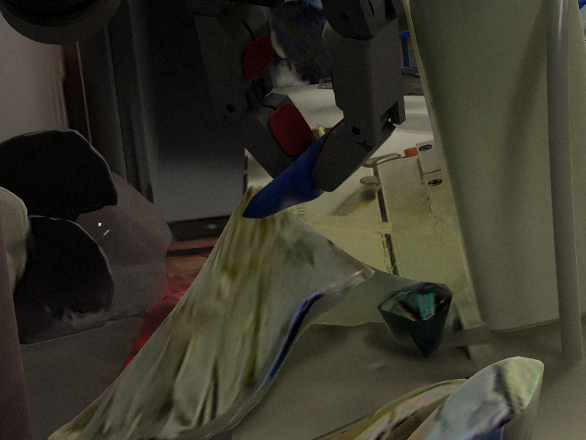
What's the distance to pixel (519, 332) from the camera position?
From the viewpoint of this photo, pixel (519, 332) is 153 centimetres away.

Where along the depth axis is pixel (413, 182), counting from the camera?
Measured from the camera, pixel (413, 182) is 194 centimetres away.

Is the gap between the camera and pixel (265, 162) smaller than 200 centimetres? (yes/no)
yes

Tell me the distance from the viewpoint to pixel (289, 295).
Pixel (289, 295) lies at roughly 149 centimetres from the camera.

Estimate depth: pixel (181, 395).
From where the picture was taken, pixel (181, 395) is about 147 centimetres away.

What depth would a depth sensor at the camera report for pixel (222, 373)?
Pixel (222, 373) has a depth from the camera of 147 centimetres.

Between pixel (222, 373) and pixel (181, 395), what's the distance?
A straight line from pixel (222, 373) to pixel (181, 395) would be 3 centimetres long.

Can you tell how far pixel (419, 286) is from the camera?
The estimated depth of pixel (419, 286) from the camera is 154 centimetres.

